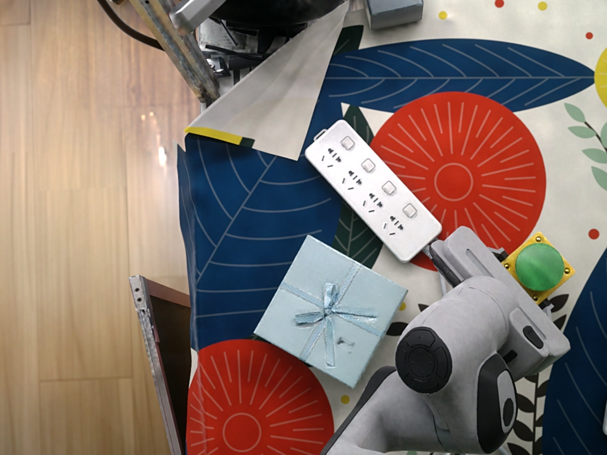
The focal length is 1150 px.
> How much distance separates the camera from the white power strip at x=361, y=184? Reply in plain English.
Its depth is about 1.57 m.
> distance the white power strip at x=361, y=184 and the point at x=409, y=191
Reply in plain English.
0.07 m
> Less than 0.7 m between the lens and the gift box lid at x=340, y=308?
no
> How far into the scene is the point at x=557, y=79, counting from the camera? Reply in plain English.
1.59 m, roughly.
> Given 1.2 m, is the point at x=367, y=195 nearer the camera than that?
no
